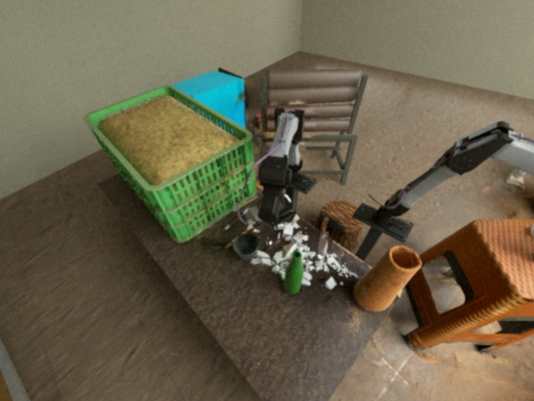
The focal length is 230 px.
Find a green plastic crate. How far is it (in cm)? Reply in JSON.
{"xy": [168, 205], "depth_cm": 76.2}
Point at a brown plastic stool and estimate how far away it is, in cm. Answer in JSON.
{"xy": [487, 250], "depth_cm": 73.0}
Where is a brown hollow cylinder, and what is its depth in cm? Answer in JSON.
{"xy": [378, 295], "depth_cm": 66.0}
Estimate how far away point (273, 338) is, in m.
0.700
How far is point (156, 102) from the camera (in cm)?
102.5
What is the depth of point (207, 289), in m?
0.802
